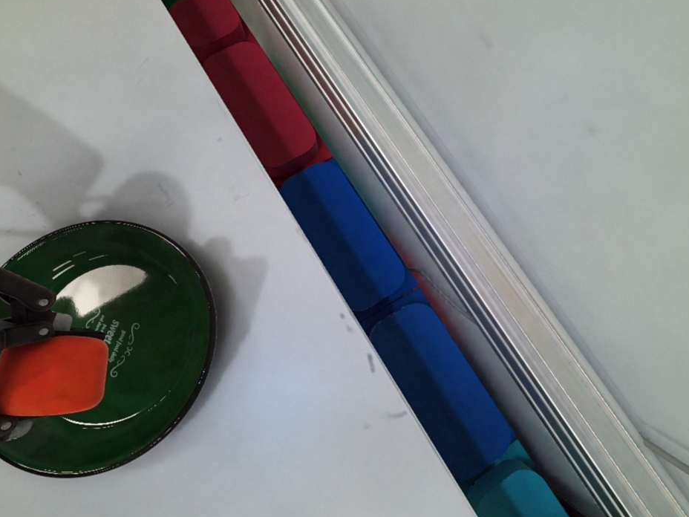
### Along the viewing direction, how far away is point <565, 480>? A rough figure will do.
The distance from the camera to point <565, 480> is 0.59 m.

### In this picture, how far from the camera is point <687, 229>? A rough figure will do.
The depth of point <687, 229> is 0.19 m.

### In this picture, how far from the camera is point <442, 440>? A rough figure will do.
From where the picture was taken, point <442, 440> is about 0.48 m away.

